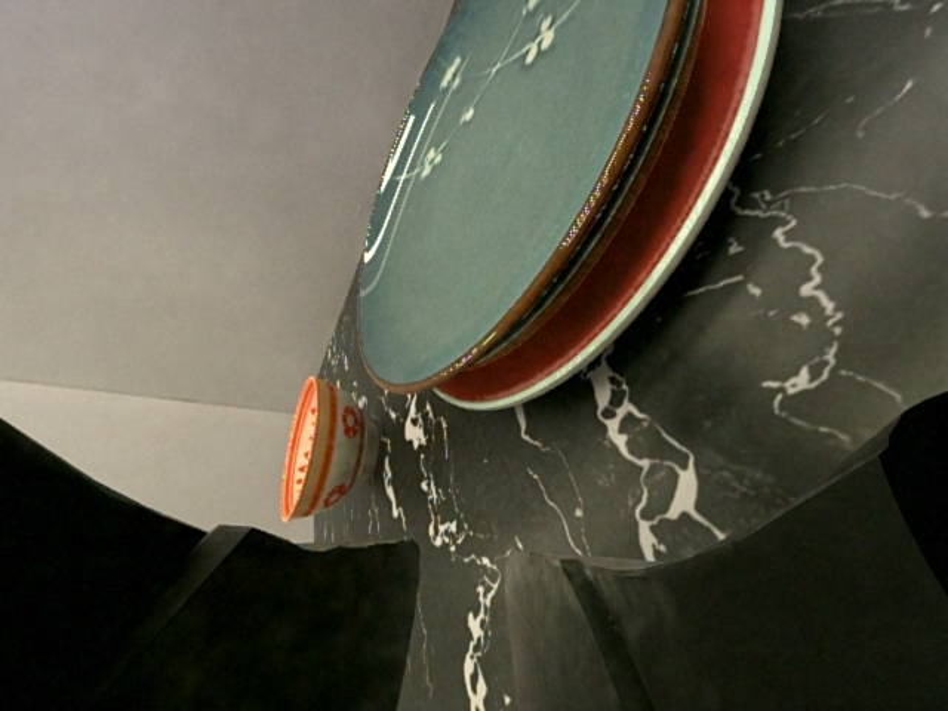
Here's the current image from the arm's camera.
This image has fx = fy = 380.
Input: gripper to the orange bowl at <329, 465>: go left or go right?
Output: Left.
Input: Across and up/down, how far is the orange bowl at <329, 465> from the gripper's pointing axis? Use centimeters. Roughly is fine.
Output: 10 centimeters to the left and 9 centimeters down.
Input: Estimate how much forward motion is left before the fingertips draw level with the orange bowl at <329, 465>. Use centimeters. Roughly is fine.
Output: 17 centimeters.
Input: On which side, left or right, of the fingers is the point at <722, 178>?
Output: Right.
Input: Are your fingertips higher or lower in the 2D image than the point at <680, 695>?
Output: Higher.
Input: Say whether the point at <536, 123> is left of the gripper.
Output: No.
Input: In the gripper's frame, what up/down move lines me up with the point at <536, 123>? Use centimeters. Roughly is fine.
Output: 10 centimeters up.
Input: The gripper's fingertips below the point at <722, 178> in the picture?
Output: Yes.
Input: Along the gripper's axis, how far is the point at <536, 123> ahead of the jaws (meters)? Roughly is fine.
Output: 0.10 meters.
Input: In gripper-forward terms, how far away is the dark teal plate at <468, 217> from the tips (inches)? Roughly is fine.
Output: 5 inches.
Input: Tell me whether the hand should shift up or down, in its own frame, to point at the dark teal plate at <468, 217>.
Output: Up.
